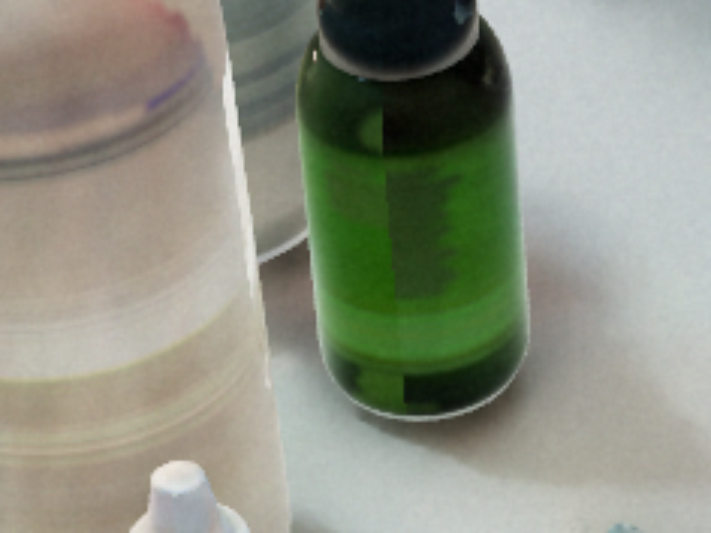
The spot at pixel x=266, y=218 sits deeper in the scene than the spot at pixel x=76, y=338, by 12.0cm.
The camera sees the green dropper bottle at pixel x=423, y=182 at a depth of 80.1cm.
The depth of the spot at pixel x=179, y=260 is 74.4cm.
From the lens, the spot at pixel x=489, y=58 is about 80.2cm away.
